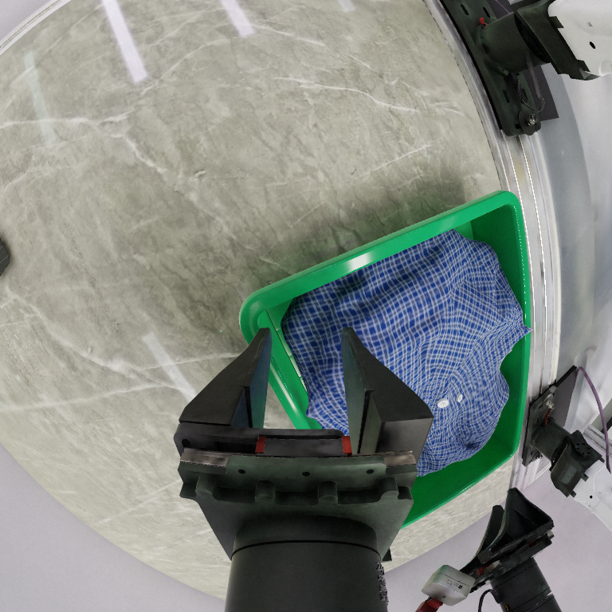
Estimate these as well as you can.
What's the offset between my fingertips and the point at (107, 34), per axis of my own frame? Use a full sentence.
=> Reaching the point at (107, 34) means the fingers travel 174 millimetres to the left, 254 millimetres up and 73 millimetres forward.
how much further forward from fingertips to the point at (290, 314)
Use a full sentence.
=> In the gripper's forward direction, the gap from the tips to the point at (290, 314) measures 51 millimetres.
What's the approach distance from the fingertips to the point at (288, 326)? Use a full sentence.
=> The axial distance from the jaws to the point at (288, 326) is 45 millimetres.
